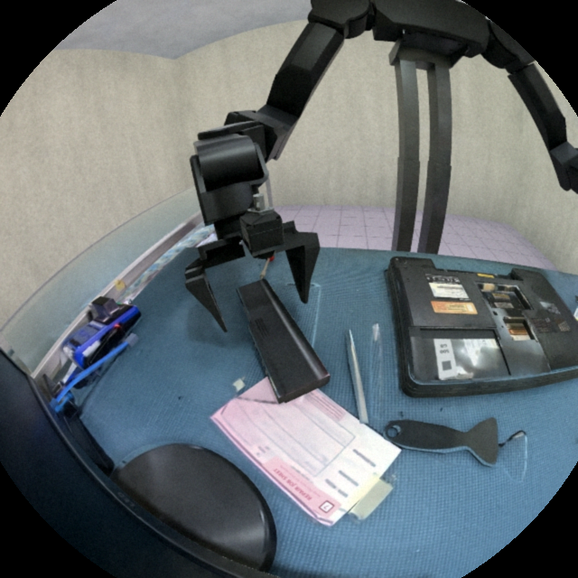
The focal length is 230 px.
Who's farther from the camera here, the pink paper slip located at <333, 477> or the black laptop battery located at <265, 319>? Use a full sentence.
Of the pink paper slip located at <333, 477> and the black laptop battery located at <265, 319>, the one with the larger depth is the black laptop battery.

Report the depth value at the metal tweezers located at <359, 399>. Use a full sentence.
From the viewpoint of this photo, the metal tweezers located at <359, 399> are 20.9 centimeters away.

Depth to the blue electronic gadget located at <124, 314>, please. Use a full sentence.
By my estimate, the blue electronic gadget located at <124, 314> is 31.6 centimeters from the camera.

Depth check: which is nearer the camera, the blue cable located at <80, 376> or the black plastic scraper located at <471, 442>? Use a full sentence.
Of the blue cable located at <80, 376> and the black plastic scraper located at <471, 442>, the camera is closer to the black plastic scraper.

